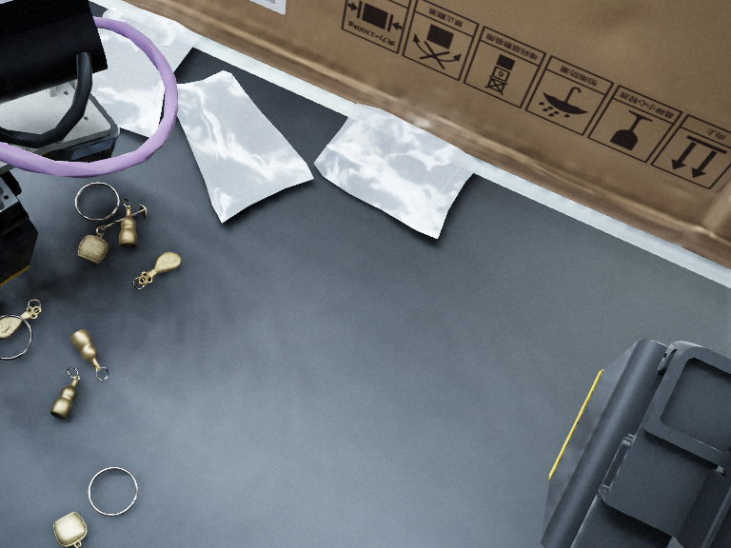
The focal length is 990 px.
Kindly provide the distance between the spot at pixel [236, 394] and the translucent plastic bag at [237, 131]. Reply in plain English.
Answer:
It's about 172 mm.
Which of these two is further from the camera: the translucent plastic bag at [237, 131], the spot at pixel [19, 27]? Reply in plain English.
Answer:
Looks like the translucent plastic bag at [237, 131].
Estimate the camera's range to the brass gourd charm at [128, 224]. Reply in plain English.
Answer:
Somewhere near 628 mm.
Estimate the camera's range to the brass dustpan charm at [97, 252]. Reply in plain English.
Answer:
Looks like 624 mm.
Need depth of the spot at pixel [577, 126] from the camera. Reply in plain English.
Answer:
It's 614 mm away.
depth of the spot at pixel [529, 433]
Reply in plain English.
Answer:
Depth: 615 mm.
